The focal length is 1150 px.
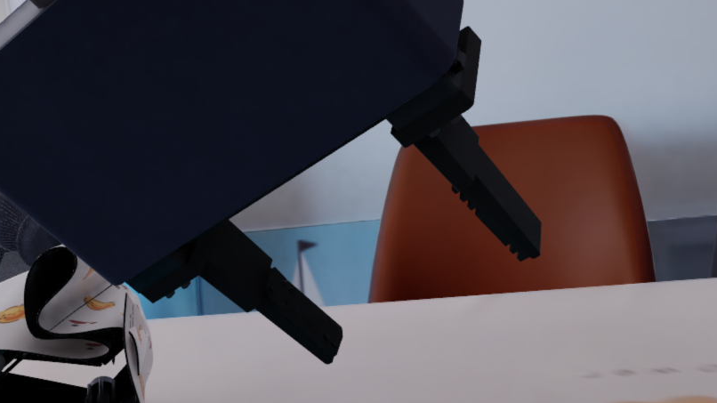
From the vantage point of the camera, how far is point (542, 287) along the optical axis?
1804mm

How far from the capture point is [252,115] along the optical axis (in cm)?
33.2

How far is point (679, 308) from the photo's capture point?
3.289 feet

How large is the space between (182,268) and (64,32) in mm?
94

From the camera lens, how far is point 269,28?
0.313 metres

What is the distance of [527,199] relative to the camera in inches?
71.86

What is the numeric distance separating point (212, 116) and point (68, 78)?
0.043 metres

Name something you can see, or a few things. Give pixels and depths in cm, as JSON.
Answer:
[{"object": "white duck print umbrella", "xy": [24, 319], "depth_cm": 75.0}]

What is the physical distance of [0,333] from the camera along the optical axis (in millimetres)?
727

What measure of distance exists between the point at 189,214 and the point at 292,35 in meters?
0.076

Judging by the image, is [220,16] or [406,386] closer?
[220,16]

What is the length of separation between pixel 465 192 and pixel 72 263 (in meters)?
0.540

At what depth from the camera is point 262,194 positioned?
14.28 inches

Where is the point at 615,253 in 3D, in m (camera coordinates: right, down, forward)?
(0.388, 0.079, 1.732)

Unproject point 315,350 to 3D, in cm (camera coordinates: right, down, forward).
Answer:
(-1.6, 5.3, 41.3)

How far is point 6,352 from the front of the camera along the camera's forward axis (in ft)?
2.560

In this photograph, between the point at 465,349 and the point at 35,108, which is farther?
the point at 465,349

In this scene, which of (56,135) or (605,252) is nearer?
(56,135)
